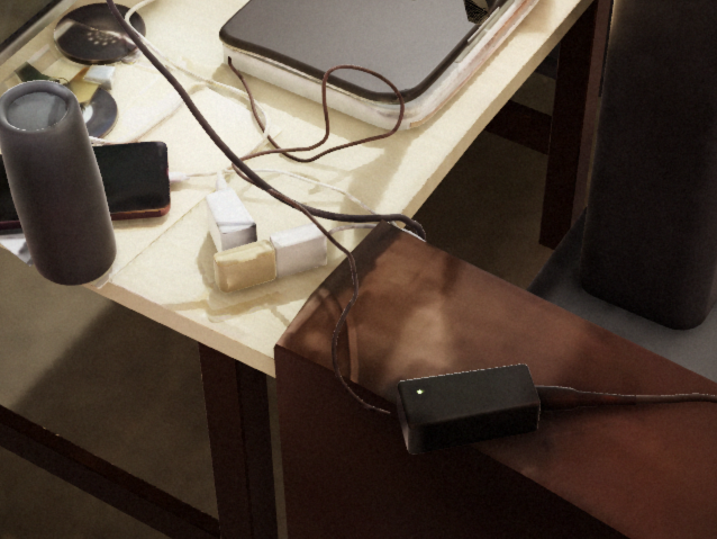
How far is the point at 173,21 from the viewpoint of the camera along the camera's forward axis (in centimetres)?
153.1

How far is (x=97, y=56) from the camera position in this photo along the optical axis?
1.485m

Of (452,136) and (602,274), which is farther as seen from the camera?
(602,274)

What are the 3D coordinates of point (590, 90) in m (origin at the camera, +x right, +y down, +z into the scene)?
(0.265, -0.204, 1.908)

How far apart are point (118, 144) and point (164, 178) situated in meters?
0.058

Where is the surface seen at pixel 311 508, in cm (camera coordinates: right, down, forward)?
(-3.8, 19.3, 135.2)

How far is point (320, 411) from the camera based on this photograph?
1249mm

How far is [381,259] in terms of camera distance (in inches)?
50.37

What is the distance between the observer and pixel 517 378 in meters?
1.160

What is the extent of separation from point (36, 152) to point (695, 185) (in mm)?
646

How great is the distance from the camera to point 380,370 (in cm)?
120.5

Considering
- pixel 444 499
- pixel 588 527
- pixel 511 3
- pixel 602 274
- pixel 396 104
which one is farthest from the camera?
pixel 602 274

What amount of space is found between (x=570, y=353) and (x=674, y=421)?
9.2cm

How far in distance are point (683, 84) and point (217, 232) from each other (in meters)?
0.449

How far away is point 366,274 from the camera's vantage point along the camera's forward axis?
49.97 inches

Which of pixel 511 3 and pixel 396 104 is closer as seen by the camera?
pixel 396 104

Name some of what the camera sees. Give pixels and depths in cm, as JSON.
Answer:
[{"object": "black cylindrical speaker", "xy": [39, 128], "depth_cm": 118.6}, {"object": "black power brick", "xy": [425, 412], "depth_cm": 114.1}, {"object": "thick black cable", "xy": [129, 33], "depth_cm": 125.2}, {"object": "small adapter", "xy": [241, 270], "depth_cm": 128.9}, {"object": "white charger block", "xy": [225, 209], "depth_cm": 131.4}, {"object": "thin dark brown cable", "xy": [401, 106], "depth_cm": 139.2}]

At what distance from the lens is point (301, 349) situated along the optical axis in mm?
1219
